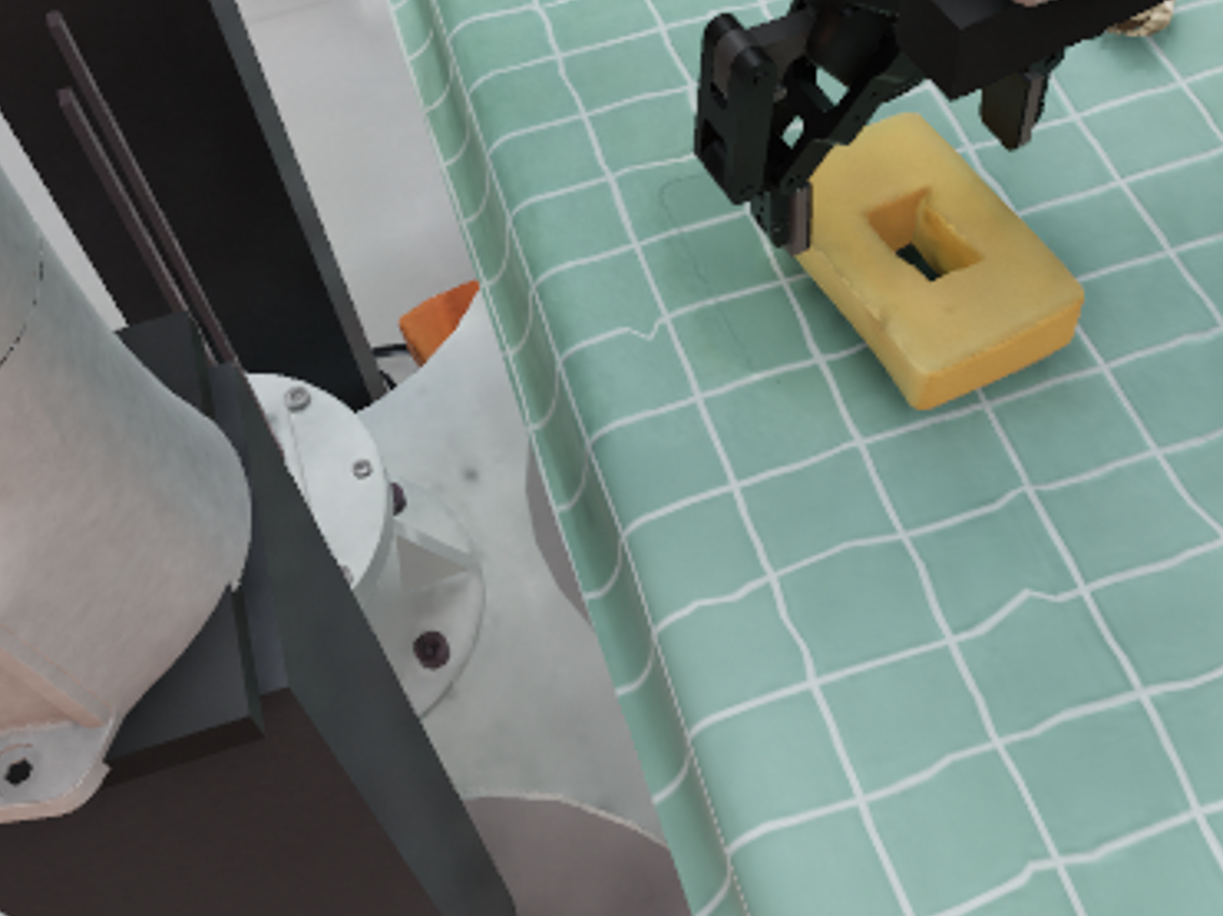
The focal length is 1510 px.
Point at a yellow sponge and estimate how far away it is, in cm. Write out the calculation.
Location: (877, 213)
Opposite edges: (850, 323), (1004, 203)
Size in pixels = √((1004 - 850)² + (323 - 203)²) = 195 px
Actual size ≈ 7.0 cm
Distance = focal length × actual size / size in pixels = 1510 × 7.0 / 195 = 54.2 cm
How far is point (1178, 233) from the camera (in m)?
0.569
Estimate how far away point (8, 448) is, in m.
0.404
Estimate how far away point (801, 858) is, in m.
0.444
